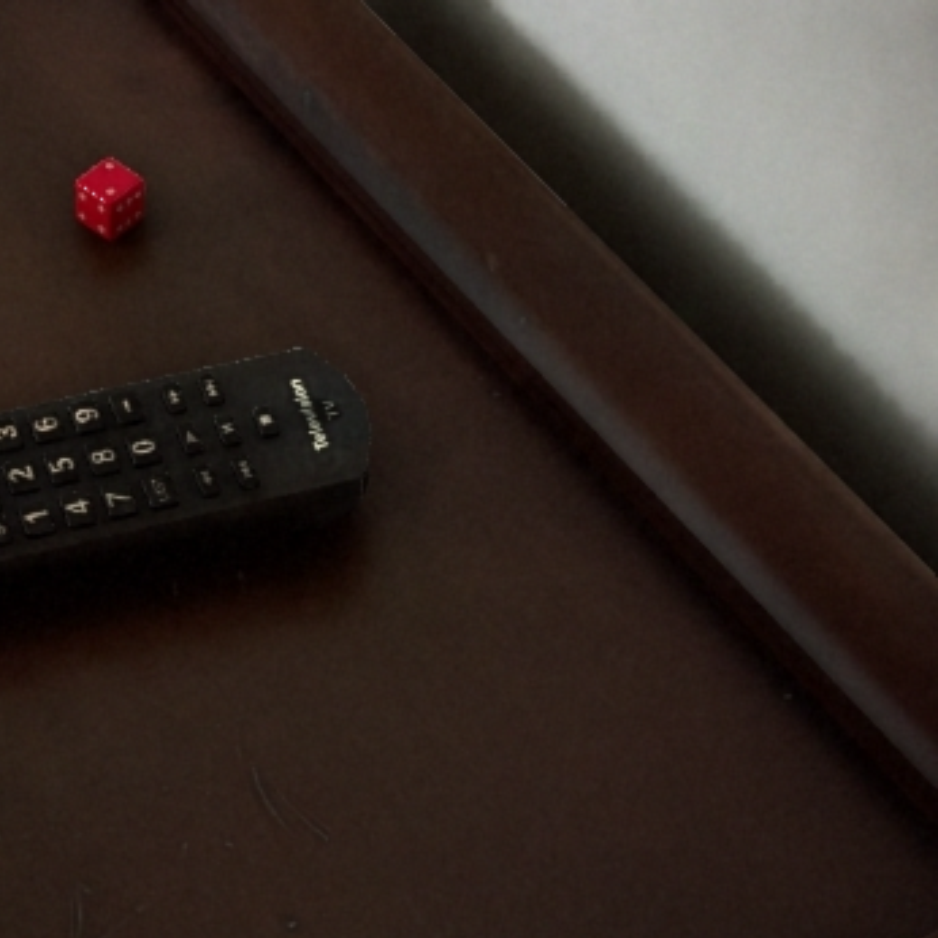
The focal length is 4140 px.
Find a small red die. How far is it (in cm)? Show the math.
Location: (112, 201)
Opposite edges: (79, 221), (139, 176)
Apparent size = √((139 − 79)² + (221 − 176)²) = 75 px
Real size ≈ 2.1 cm
Depth = focal length × real size ÷ apparent size = 4140 × 2.1 ÷ 75 = 115.9 cm
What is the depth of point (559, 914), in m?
0.974
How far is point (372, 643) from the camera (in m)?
1.031
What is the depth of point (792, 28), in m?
1.036
